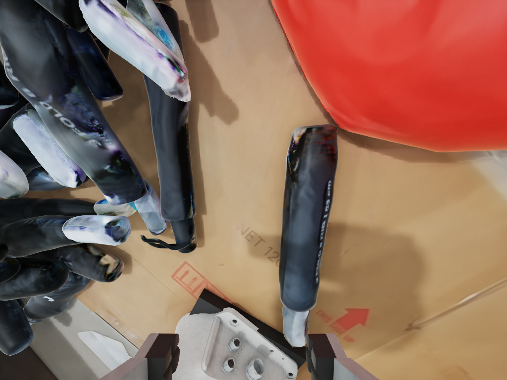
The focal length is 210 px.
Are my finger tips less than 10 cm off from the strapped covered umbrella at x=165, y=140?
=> No
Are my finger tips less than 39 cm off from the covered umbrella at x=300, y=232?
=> Yes
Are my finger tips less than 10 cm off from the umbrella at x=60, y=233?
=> No
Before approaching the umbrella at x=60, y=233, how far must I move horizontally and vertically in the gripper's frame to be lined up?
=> 24.8 cm to the left / 1.5 cm up
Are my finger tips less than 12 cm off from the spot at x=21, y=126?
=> No
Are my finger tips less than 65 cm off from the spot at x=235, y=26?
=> Yes
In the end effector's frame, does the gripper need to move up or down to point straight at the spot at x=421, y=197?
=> Up
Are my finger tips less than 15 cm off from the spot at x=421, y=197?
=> No
